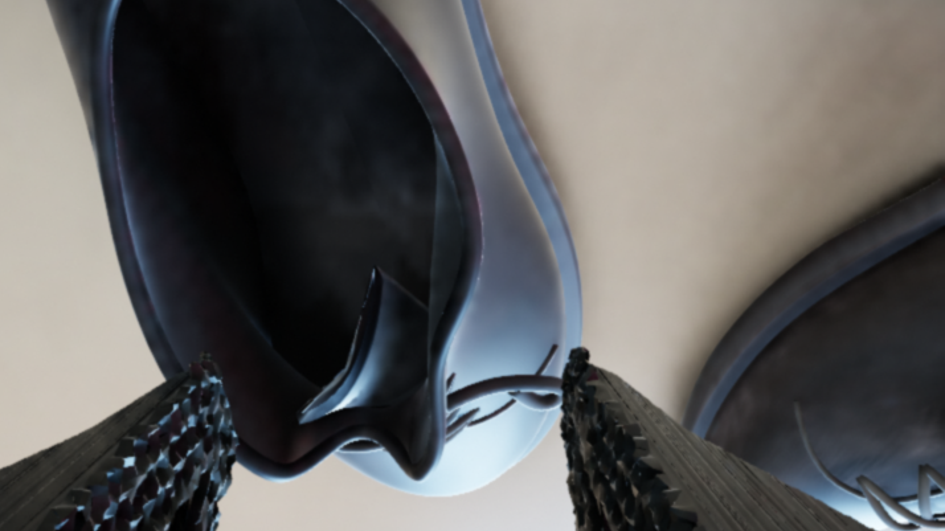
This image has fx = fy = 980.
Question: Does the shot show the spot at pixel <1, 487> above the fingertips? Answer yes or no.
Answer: No.

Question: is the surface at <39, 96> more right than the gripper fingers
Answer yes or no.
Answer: No.

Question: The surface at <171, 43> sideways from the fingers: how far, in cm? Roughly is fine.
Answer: 6 cm left.

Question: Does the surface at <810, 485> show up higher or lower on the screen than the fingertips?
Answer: Lower.

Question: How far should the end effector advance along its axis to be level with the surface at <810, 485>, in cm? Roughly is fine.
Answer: ~12 cm.

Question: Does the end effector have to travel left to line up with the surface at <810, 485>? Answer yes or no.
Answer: No.

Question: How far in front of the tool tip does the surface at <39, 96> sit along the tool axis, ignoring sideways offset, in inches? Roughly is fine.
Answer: ~6 in.

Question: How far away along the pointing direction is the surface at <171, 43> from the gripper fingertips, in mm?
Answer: ~116 mm.

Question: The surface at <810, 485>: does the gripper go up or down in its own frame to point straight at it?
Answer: Down.

